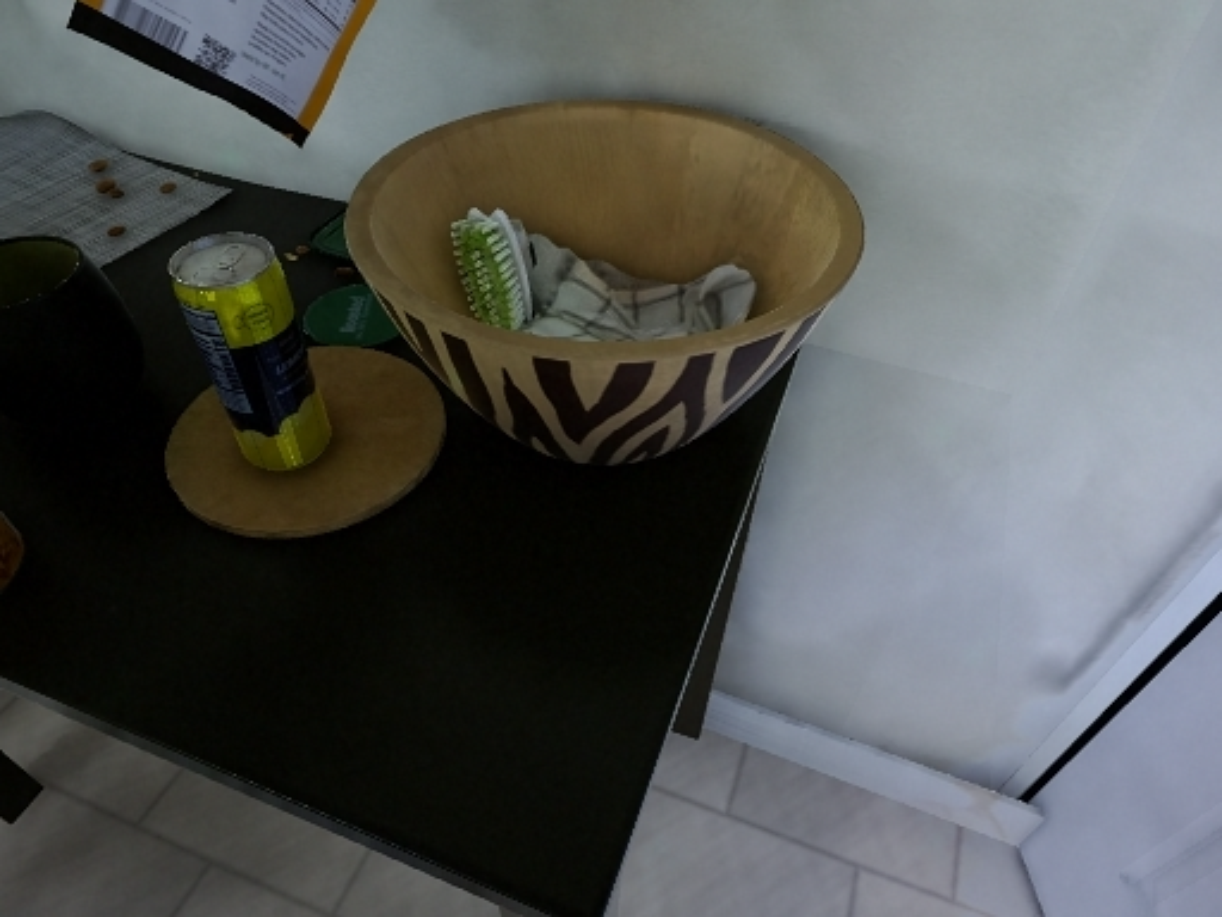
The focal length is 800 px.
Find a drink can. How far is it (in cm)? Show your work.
Position in the image: (247, 275)
Opposite edges: (210, 236), (305, 465)
Size in pixels = √((305 - 210)² + (465 - 236)²) = 248 px
Actual size ≈ 14.7 cm
Distance = focal length · actual size / size in pixels = 800 · 14.7 / 248 = 47.4 cm
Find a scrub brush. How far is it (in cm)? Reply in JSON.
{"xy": [507, 271], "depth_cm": 55.0}
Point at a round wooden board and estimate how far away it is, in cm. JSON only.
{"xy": [406, 411], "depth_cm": 56.3}
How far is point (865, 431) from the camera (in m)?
0.734
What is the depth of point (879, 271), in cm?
62.6
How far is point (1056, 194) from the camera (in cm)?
54.2
